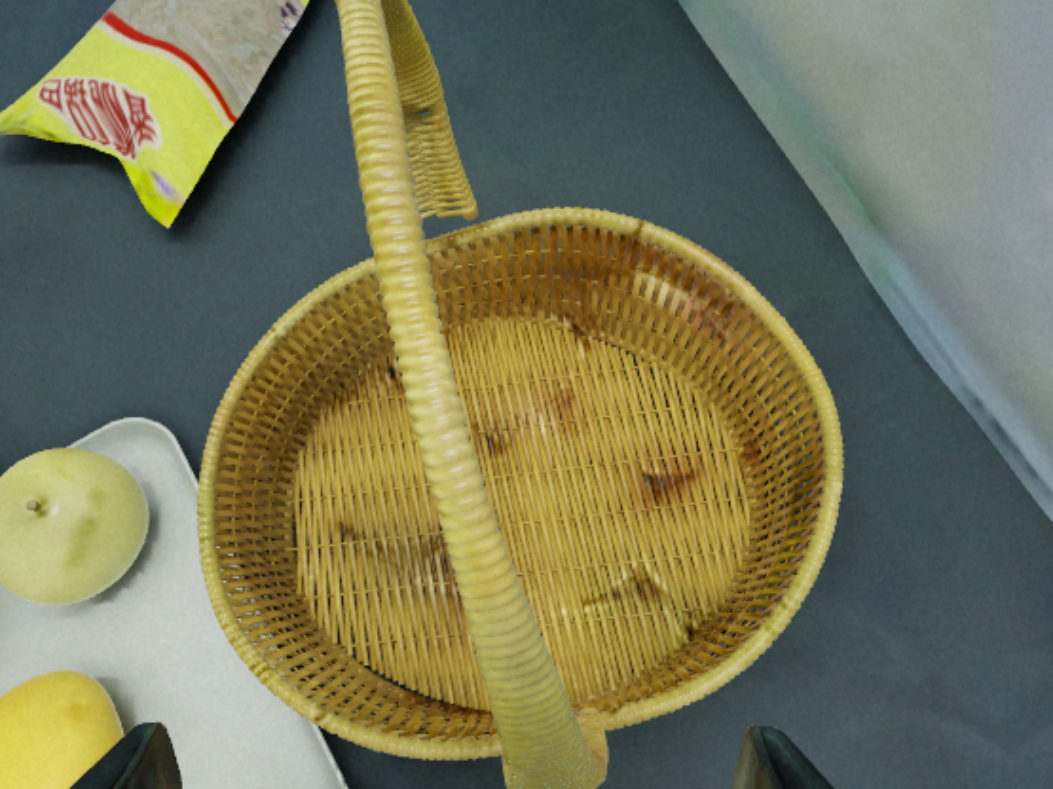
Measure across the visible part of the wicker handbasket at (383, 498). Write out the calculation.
True span ≈ 25.0 cm
Edges: (242, 661), (628, 216)
Span in pixels = √((628 - 242)² + (661 - 216)²) = 589 px
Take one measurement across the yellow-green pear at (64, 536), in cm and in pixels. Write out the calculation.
True span ≈ 7.2 cm
Edges: (64, 447), (64, 605)
Span in pixels = 605 - 447 = 158 px
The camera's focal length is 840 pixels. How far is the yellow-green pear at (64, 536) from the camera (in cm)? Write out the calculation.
Depth = focal length · true span / span in pixels = 840 · 7.2 / 158 = 38.3 cm
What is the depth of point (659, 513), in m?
0.418
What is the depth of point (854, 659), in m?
0.387
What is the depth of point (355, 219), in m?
0.493
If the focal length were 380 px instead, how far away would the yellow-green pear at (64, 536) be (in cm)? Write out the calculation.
Depth = focal length · true span / span in pixels = 380 · 7.2 / 158 = 17.3 cm
